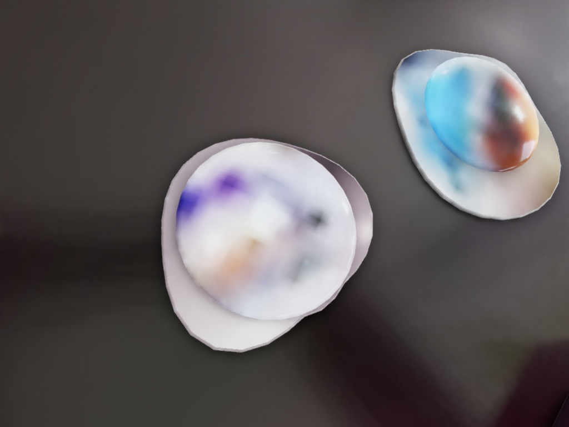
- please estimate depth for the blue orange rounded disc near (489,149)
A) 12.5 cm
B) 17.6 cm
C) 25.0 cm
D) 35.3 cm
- B
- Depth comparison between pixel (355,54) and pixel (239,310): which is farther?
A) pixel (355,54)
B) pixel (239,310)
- A
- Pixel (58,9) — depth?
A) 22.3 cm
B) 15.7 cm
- B
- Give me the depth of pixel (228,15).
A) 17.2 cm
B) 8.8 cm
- A
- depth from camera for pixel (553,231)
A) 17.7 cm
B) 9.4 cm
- A
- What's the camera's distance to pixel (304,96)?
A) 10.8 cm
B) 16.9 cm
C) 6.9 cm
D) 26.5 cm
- B
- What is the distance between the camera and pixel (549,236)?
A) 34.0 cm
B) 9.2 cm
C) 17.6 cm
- C
